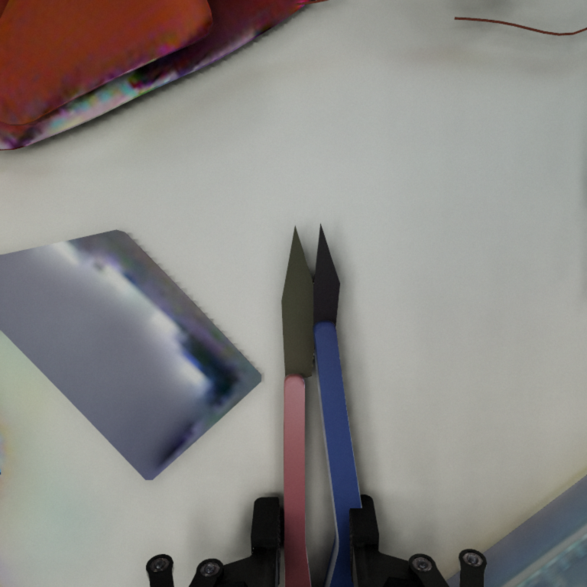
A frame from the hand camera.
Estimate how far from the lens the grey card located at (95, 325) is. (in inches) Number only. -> 7.1
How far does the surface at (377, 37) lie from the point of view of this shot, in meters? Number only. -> 0.184
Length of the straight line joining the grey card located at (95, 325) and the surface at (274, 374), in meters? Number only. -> 0.061
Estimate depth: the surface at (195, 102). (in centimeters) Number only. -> 18.4
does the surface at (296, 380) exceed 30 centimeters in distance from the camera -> nope
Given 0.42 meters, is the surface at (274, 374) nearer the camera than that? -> yep
